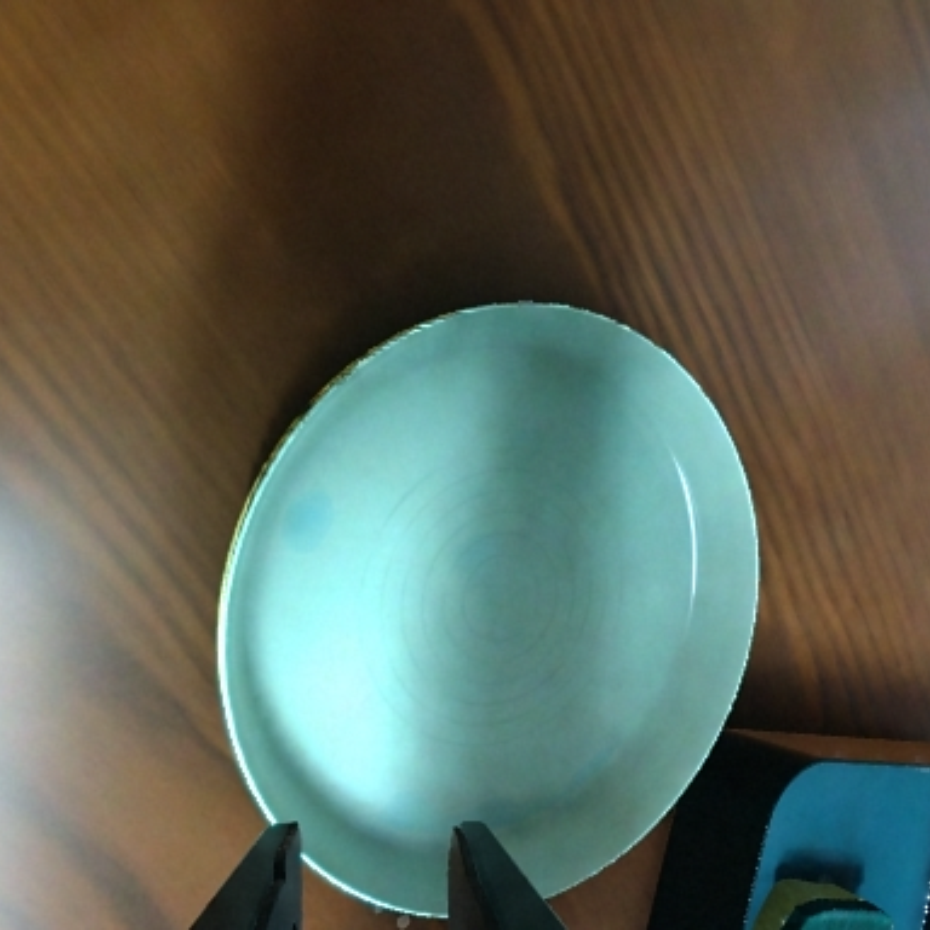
<question>Still short of pixel [681, 478] after the jaws advance 110 mm straight ahead?</question>
<answer>Yes</answer>
<question>how far to pixel [110, 219] from gripper tips in each direction
Answer in mm. Positive means right and down and forward.</question>
<answer>[-69, -91, 117]</answer>
<question>Gripper-to-pixel [681, 478] alignment offset, please. Answer in mm. Count right and down as positive.</question>
<answer>[110, -7]</answer>
<question>How far ahead, along the approach direction, is the pale green plate seen at [589, 662] from the gripper fingers? Answer in mm.</question>
<answer>135</answer>
<question>The pale green plate seen at [589, 662] is on the left or the right of the end effector?</question>
<answer>right</answer>
<question>how far ahead along the gripper direction is pixel [686, 558]
Answer in mm.</question>
<answer>155</answer>
<question>To grab pixel [686, 558], do I steer left or right?</question>
<answer>right</answer>
